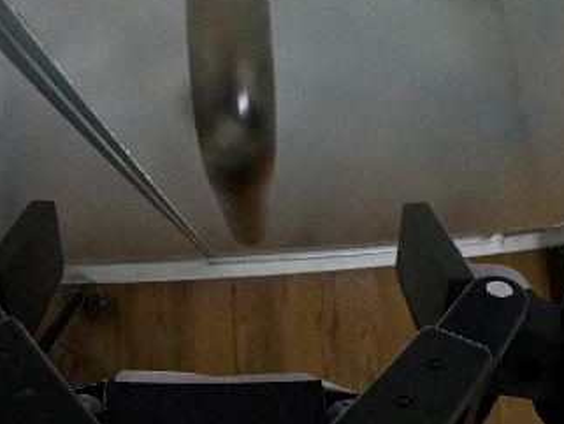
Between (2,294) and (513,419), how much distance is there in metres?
1.35

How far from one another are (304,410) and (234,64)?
0.226 feet

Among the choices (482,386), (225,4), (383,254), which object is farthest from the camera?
(383,254)

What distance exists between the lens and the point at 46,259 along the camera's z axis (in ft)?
0.43

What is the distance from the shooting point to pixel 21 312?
0.11 meters

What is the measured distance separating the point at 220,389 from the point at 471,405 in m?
0.04

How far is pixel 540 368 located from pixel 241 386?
5.6 cm

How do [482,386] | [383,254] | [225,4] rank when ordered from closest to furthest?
[482,386] < [225,4] < [383,254]

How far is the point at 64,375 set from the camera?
1.19 m

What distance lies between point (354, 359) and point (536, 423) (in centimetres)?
47.7

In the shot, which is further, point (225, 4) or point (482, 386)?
point (225, 4)

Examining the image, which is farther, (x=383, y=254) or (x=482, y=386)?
(x=383, y=254)

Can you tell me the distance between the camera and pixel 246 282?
124.4 cm

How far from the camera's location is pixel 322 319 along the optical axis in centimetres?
124.0

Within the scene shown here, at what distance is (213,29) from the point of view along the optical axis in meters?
0.11

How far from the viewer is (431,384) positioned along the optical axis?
0.07m

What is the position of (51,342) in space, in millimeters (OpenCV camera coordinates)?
(-448, 263, 1072)

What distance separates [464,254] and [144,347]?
28.68 inches

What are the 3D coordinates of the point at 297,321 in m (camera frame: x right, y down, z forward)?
(0.035, 0.233, 1.237)

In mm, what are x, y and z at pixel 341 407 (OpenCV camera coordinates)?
(9, 28, 80)

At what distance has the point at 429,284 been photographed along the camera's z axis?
4.74 inches

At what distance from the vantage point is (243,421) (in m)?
0.08
